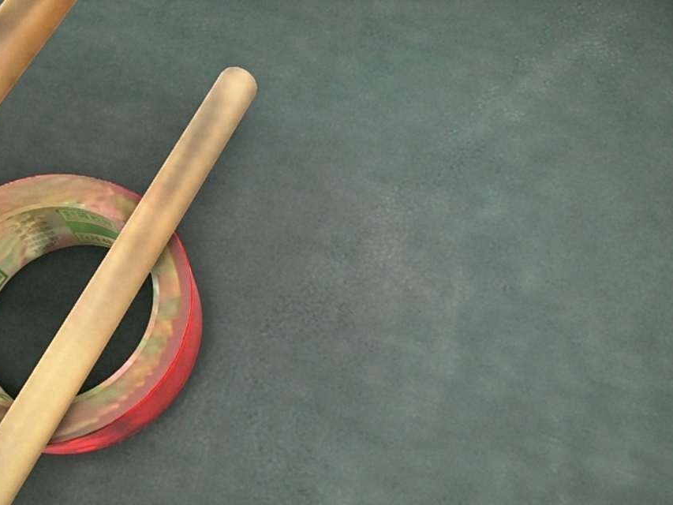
### What is the distance between the camera and the wooden drumstick at pixel 58,382?
0.227 m

### Quick sanity check: point 333,431 more than 0.4 m out from the camera? Write 1 for yes and 0 for no.
0

### camera to point 154,123 distance pls
0.328 m

### Distance from camera to point 110,342: does it exceed 0.21 m? Write 1 for yes and 0 for no.
1

### Could you figure out which of point 387,124 and point 205,476 is farther away?
Point 387,124

### How far are point 154,123 and the wooden drumstick at pixel 58,382 from each other?
0.145 m

### What's the z-distance of point 293,428 from the camera?
0.285 m

